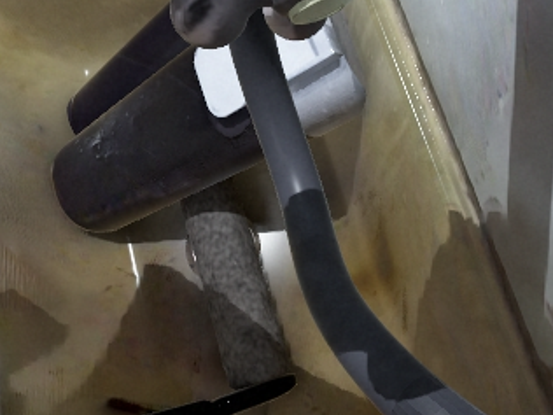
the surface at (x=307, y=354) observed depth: 60.0 cm
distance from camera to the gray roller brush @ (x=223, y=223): 57.7 cm
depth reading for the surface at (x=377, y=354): 19.1 cm
